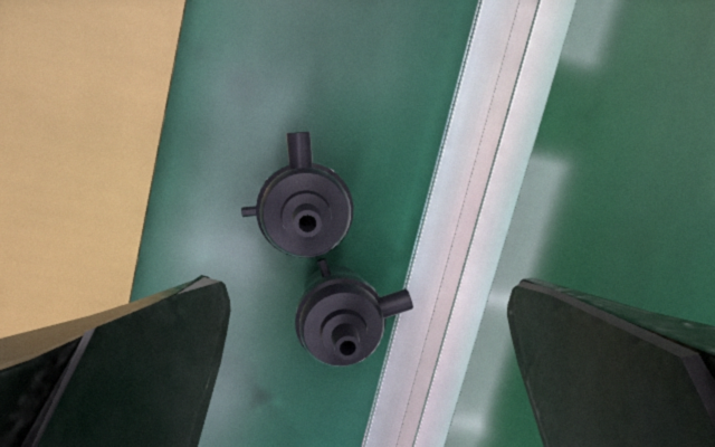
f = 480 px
What is the distance between the camera and the point at [78, 115] in mm? -> 182 mm.
What is the distance between the camera and the point at [412, 136] in mm? -> 205 mm.
What is the distance between the camera and the point at [146, 192] in mm? -> 191 mm.
What is the distance between the camera and the point at [55, 13] in mm? -> 174 mm.
What is the distance between the camera and the point at [22, 307] in mm? -> 194 mm.
